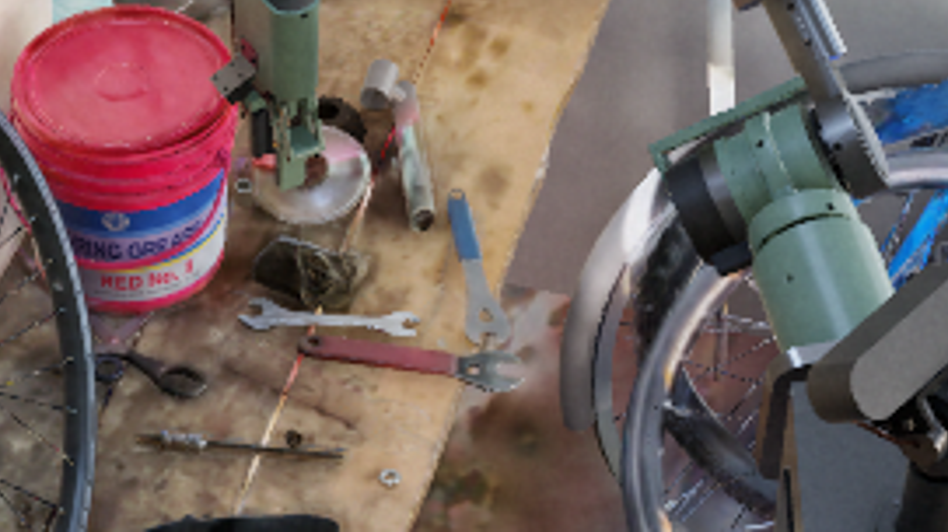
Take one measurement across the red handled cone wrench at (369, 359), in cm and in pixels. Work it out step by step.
True span ≈ 16.8 cm
Endpoints: (301, 353), (496, 371)
Span in the image = √((496 - 301)² + (371 - 353)²) = 196 px
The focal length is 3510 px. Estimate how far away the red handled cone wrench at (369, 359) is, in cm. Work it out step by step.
Distance from the camera = focal length · true span / span in the image = 3510 · 16.8 / 196 = 300.9 cm
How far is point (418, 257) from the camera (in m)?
3.124
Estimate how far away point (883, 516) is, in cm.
232.5
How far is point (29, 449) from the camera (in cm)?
296.5
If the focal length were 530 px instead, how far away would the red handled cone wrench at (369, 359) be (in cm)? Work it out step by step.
Distance from the camera = focal length · true span / span in the image = 530 · 16.8 / 196 = 45.4 cm
